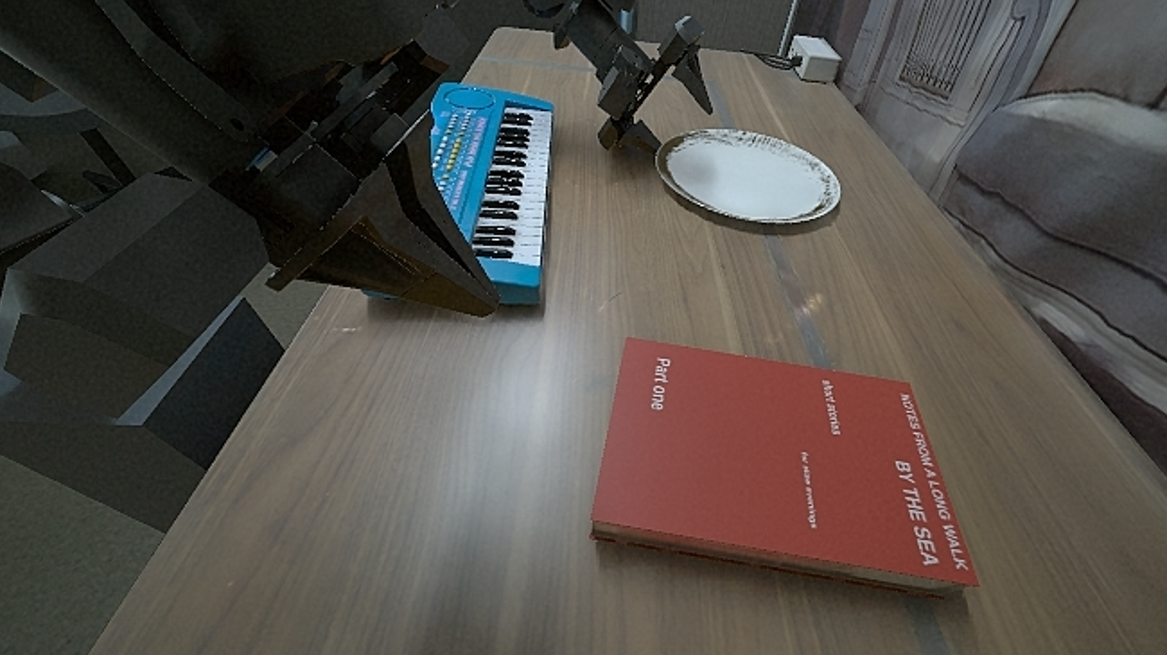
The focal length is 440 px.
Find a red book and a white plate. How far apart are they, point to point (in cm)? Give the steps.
Red book: pixel (830, 458), depth ~ 31.5 cm
White plate: pixel (722, 171), depth ~ 64.7 cm
Offset across the image ~ 34.7 cm
Depth offset = 64.7 - 31.5 = 33.2 cm
Straight-line distance = sqrt(offset across the image**2 + depth offset**2) = sqrt(34.7**2 + 33.2**2) = 48.0 cm
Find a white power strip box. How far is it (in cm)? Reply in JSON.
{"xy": [810, 65], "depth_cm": 91.8}
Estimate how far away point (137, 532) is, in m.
1.059
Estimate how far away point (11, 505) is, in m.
1.072
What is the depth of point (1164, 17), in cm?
37.5
